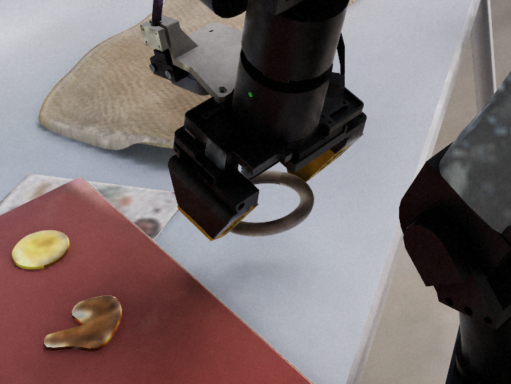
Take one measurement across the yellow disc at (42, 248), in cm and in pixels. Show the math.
True size ≈ 4.4 cm
Edges: (12, 259), (69, 240)
Apparent size = √((69 − 12)² + (259 − 240)²) = 60 px
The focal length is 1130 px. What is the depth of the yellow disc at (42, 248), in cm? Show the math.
Distance from the camera = focal length × true size / apparent size = 1130 × 4.4 / 60 = 82.9 cm
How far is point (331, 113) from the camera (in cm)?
72.4
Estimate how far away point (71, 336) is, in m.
0.76
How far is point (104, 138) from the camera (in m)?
0.98
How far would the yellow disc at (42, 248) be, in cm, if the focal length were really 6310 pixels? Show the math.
Distance from the camera = focal length × true size / apparent size = 6310 × 4.4 / 60 = 462.7 cm
